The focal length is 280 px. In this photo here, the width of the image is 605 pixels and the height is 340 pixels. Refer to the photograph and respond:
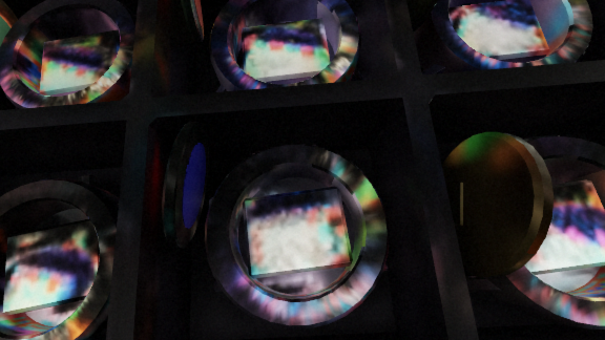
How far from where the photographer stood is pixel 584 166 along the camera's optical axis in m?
0.082

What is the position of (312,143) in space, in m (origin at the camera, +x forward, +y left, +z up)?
(0.090, -0.003, 0.008)

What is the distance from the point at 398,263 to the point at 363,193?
0.069 feet

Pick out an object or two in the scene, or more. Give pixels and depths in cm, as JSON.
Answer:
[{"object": "shiny disc", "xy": [285, 215], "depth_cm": 7.9}]

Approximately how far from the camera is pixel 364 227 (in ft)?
0.239

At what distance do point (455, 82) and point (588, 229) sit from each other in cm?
5.3

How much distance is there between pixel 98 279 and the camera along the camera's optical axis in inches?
2.63

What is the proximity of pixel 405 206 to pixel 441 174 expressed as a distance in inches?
0.44

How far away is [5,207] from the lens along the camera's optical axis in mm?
72

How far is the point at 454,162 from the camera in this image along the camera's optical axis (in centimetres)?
7.4

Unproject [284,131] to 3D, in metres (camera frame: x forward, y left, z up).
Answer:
(0.082, 0.006, 0.010)

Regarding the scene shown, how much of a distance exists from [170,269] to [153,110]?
0.041m

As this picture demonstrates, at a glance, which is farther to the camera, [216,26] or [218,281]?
[216,26]

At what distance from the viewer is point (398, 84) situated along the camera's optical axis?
7.4cm

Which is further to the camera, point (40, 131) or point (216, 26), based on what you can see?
point (216, 26)

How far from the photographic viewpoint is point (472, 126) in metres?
0.089

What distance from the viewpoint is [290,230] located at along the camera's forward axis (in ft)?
0.254
